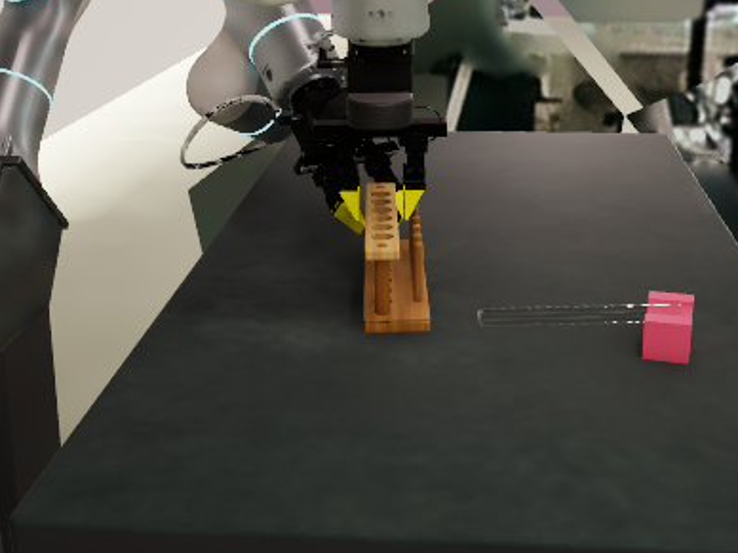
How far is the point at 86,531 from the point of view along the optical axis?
78.2 cm

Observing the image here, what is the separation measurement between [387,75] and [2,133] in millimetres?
652

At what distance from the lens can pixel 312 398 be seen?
954mm

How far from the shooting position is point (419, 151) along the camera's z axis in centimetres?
112.7

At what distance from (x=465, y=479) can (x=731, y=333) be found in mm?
386

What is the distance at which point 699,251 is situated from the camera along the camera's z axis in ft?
4.237

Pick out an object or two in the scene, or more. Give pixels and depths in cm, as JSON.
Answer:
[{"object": "wooden test tube rack", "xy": [400, 270], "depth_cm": 120.4}, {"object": "pink holder block", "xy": [670, 339], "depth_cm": 100.3}, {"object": "clear test tube", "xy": [535, 316], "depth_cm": 106.5}]

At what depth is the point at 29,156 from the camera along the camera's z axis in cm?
150.3

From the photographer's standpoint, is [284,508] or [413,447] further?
[413,447]

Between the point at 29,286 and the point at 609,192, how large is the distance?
0.807 metres

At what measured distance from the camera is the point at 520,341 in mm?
1059

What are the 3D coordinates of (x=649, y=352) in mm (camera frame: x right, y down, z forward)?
(261, 71, 1013)

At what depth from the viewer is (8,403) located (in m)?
1.441

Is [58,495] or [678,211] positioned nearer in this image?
[58,495]

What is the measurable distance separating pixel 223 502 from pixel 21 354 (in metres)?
0.762

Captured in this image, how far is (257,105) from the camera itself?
55.70 inches

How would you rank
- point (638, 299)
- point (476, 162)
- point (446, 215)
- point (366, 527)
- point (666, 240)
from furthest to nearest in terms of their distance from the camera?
1. point (476, 162)
2. point (446, 215)
3. point (666, 240)
4. point (638, 299)
5. point (366, 527)

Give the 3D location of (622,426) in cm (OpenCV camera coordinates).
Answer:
(20.9, 12.3, 89.8)
